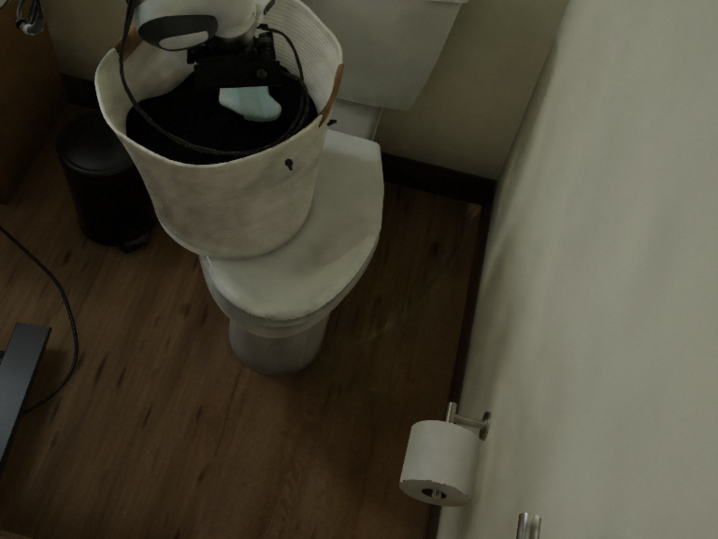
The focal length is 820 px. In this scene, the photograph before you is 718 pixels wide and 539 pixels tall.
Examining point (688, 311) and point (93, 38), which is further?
point (93, 38)

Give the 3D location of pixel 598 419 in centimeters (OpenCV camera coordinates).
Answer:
(23.2, 14.5, 79.0)

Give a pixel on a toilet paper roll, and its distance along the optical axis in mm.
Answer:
[442, 457], 1310 mm

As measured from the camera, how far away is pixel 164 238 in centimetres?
211.0

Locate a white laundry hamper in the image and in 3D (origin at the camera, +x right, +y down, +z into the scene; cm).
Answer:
[246,219], at (-20.2, -9.0, 146.3)

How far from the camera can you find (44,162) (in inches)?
86.47

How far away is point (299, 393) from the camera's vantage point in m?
1.920

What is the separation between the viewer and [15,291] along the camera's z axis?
6.497 ft

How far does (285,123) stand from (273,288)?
12.23 inches

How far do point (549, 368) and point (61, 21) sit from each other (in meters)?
1.607

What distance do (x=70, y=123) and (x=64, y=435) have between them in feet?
2.345

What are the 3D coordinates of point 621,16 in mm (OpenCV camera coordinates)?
(368, -355, 1145)

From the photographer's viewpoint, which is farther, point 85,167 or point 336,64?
point 85,167

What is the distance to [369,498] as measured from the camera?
71.08 inches

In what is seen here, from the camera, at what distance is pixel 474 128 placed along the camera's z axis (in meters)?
2.049

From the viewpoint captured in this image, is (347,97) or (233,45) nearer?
(233,45)

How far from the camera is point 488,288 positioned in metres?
1.824

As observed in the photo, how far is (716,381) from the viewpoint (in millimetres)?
553

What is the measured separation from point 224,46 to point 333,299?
544 millimetres
